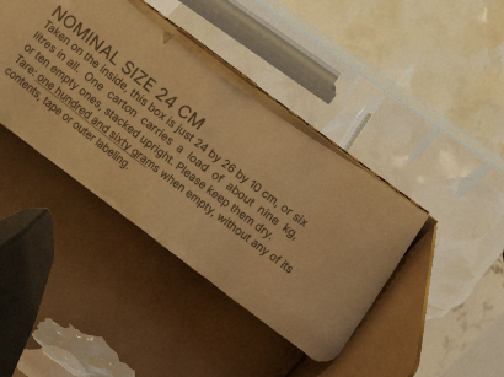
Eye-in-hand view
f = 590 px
**Is the target, the point at (123, 167), left or right of where the fingers are?**
Left

**would 240 millimetres of forward travel leave the gripper short of the point at (123, 167)
(Y/N)**
N

